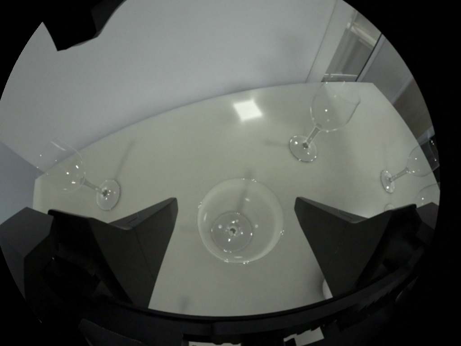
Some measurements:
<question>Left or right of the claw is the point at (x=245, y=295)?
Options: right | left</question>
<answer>right</answer>
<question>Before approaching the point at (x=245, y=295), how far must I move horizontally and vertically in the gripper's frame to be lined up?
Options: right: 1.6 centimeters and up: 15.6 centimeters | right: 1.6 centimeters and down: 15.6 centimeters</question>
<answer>right: 1.6 centimeters and down: 15.6 centimeters</answer>
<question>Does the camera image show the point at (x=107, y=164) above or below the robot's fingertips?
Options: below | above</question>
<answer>above</answer>
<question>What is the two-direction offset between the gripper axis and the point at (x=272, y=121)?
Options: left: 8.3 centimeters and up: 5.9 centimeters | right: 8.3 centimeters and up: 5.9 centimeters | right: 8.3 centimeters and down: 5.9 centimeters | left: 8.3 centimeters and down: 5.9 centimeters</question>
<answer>right: 8.3 centimeters and up: 5.9 centimeters</answer>
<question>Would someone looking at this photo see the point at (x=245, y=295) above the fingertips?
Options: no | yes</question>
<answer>no</answer>
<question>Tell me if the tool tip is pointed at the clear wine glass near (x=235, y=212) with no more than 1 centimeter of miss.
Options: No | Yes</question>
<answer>No</answer>
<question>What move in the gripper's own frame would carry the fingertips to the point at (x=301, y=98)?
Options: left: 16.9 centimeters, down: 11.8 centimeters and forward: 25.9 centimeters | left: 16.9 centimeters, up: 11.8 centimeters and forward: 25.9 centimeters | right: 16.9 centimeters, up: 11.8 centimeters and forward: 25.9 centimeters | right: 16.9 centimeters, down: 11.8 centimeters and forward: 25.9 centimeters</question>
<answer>right: 16.9 centimeters, up: 11.8 centimeters and forward: 25.9 centimeters</answer>
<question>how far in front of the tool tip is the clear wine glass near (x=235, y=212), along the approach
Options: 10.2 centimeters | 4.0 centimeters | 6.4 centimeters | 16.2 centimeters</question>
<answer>4.0 centimeters</answer>
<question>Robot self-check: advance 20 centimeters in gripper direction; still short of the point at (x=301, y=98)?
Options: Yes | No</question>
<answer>Yes</answer>
